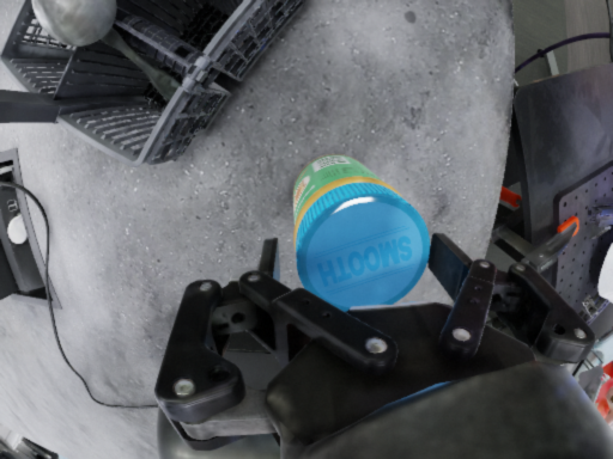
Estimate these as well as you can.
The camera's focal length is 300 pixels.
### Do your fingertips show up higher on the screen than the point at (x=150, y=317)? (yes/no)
yes

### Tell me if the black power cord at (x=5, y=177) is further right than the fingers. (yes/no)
no

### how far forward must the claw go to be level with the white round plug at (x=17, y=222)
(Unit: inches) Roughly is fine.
4 inches

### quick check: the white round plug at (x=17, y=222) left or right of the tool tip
left

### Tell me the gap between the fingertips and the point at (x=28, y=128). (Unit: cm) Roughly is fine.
37 centimetres

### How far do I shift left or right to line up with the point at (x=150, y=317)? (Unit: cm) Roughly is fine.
21 centimetres left

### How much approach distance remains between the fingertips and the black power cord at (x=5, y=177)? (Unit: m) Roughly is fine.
0.11 metres

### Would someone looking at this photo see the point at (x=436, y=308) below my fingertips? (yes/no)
yes

